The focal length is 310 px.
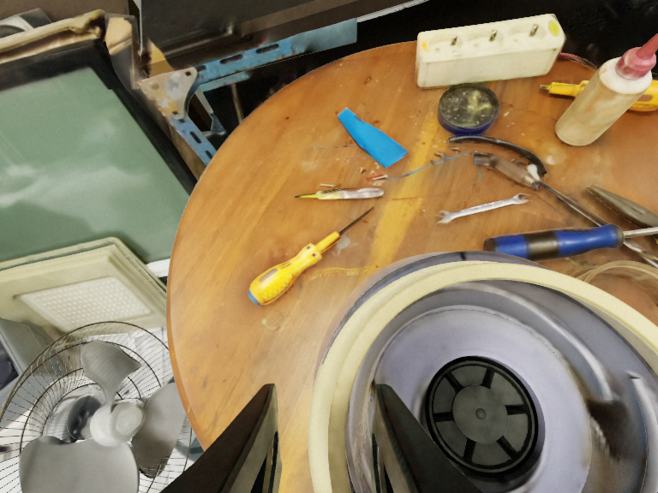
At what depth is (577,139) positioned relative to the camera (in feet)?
1.081

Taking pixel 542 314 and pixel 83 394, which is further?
pixel 83 394

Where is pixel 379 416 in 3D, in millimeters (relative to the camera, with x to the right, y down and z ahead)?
(12, 41, 75)

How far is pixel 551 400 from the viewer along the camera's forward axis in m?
0.120

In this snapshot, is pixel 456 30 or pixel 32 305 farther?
pixel 32 305

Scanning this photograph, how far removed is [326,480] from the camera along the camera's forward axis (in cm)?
14.5

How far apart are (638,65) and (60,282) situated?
117.2 centimetres

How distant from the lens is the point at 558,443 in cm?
11.5

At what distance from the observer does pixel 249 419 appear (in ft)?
0.232

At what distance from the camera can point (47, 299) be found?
2.888 feet

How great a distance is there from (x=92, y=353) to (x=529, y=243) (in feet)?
2.129

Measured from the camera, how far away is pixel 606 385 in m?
0.116

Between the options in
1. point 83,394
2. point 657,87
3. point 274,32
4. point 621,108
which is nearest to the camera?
point 621,108

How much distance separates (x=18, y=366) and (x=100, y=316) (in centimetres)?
21.2

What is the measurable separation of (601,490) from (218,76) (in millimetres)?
527

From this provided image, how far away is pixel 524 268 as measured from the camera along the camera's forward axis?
10.3 cm

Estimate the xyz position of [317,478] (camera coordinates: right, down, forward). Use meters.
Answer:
(-0.006, 0.117, 0.157)
